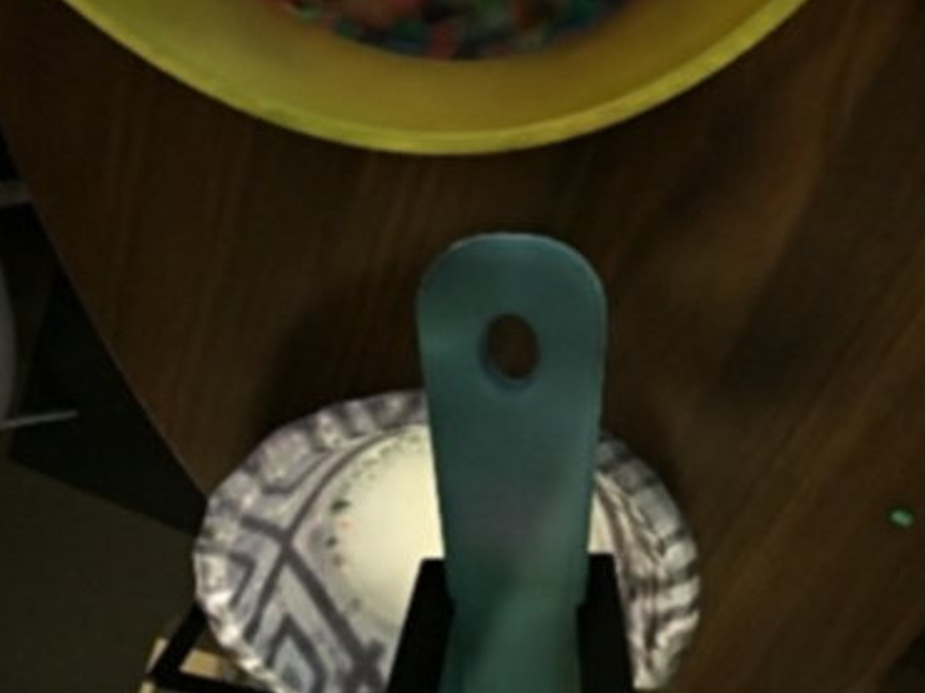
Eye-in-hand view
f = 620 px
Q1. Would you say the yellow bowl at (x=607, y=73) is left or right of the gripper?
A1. To reach the yellow bowl at (x=607, y=73), the hand has to go right.

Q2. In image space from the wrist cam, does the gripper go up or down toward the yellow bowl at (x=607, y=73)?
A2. In this camera frame, the fingers aim at the yellow bowl at (x=607, y=73) once they move up.

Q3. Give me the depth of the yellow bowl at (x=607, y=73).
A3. Measured from the camera, the yellow bowl at (x=607, y=73) is 11.5cm away.

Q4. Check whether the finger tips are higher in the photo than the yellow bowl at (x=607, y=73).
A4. No.

